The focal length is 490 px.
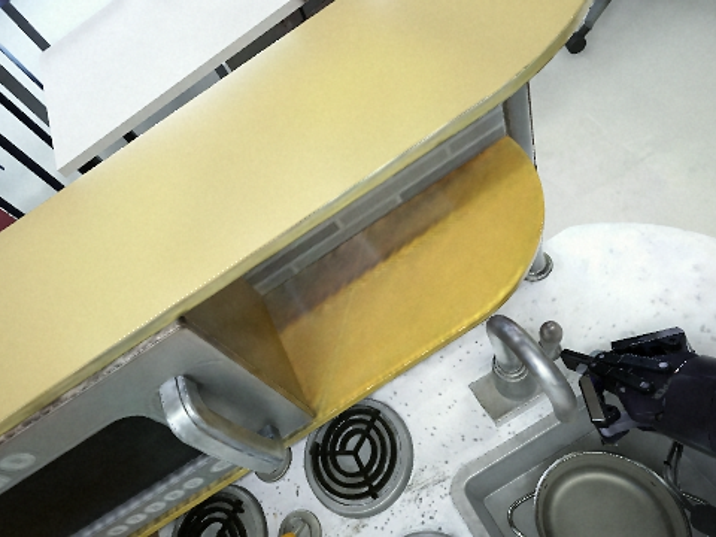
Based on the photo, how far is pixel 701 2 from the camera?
5.049 ft

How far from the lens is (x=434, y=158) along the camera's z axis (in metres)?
0.42

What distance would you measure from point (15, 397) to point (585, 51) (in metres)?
1.79

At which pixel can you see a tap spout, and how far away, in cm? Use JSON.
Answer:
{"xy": [563, 396], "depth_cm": 38.0}

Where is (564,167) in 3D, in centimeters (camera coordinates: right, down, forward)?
(56.6, -27.8, 139.1)

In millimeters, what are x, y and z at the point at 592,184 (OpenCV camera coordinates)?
(615, -222, 1334)

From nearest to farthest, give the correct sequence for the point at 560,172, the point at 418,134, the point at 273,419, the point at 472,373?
the point at 418,134 → the point at 273,419 → the point at 472,373 → the point at 560,172

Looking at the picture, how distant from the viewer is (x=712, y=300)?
548 millimetres

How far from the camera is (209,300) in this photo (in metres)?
0.30

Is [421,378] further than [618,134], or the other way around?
[618,134]

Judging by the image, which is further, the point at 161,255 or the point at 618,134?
the point at 618,134

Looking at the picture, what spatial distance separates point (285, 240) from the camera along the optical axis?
0.731 feet

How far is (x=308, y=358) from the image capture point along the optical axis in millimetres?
388

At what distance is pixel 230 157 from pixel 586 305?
0.48 m

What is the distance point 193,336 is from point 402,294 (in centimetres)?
19.2

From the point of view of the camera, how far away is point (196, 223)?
0.24 meters

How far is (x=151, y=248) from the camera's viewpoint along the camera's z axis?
0.25m

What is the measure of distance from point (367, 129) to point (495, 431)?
0.42 meters
